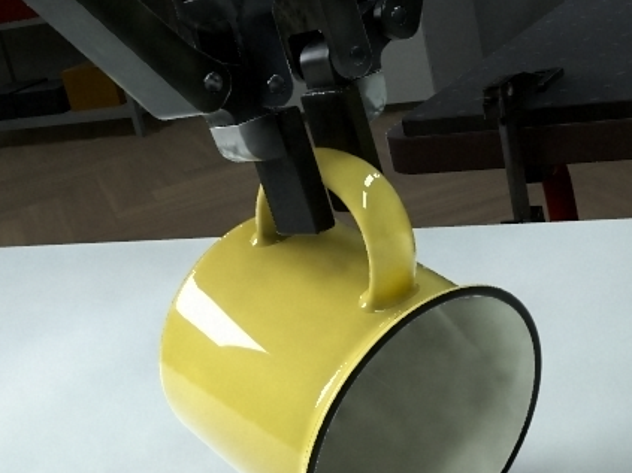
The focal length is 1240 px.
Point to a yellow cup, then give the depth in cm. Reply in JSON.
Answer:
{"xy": [302, 366], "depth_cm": 34.6}

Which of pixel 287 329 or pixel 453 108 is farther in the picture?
pixel 453 108

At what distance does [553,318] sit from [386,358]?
6.21 inches

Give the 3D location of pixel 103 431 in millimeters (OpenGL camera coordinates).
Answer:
(-96, -89, -564)

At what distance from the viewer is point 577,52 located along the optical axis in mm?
900

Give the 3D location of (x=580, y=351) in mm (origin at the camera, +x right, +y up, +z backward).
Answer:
(113, -49, -526)

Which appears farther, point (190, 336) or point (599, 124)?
point (599, 124)

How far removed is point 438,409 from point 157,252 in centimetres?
43.0

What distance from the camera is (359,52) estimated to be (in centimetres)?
34.7

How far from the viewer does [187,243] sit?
818 mm

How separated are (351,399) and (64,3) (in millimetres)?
186

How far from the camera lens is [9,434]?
0.587 m

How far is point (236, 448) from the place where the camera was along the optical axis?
1.211 feet

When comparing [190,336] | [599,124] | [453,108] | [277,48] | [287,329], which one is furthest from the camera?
[453,108]

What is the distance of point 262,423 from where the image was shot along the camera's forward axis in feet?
1.162

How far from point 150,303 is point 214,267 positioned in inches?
13.57

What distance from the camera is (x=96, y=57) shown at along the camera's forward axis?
0.327 m

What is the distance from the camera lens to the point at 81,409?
0.595 m
